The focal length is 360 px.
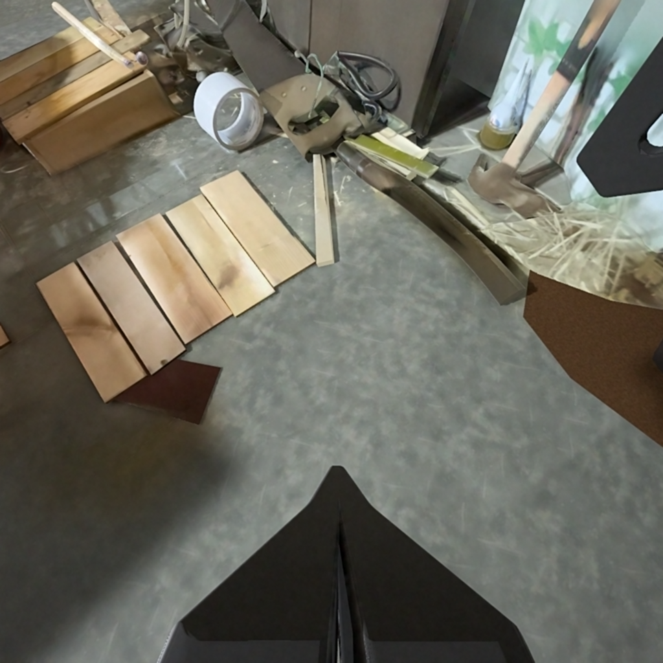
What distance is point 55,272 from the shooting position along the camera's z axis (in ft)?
1.62

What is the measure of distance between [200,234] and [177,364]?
198 mm

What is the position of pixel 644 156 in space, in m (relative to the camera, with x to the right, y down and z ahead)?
(0.077, -0.043, 0.088)

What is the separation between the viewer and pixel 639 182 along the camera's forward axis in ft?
0.30

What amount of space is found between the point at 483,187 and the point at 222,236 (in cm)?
38.6

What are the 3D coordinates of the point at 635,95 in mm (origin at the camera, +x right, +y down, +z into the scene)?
(70, -54, 82)

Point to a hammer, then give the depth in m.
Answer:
(491, 182), 0.516 m

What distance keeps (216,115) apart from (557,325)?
0.56m

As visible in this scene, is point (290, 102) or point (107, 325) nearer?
point (107, 325)

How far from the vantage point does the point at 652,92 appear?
0.262 feet

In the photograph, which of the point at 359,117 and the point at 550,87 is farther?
the point at 359,117

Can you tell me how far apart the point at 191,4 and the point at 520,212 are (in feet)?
2.44

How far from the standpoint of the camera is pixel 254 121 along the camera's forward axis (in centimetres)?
59.4

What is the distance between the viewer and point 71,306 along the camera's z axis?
47.0 centimetres

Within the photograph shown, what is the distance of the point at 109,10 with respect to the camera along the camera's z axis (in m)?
0.63

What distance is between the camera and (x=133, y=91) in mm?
566

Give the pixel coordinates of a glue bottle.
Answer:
(498,116)

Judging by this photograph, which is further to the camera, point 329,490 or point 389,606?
point 329,490

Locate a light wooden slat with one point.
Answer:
[171,265]

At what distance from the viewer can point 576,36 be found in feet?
1.33

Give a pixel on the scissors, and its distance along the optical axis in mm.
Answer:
(368, 100), 567 mm
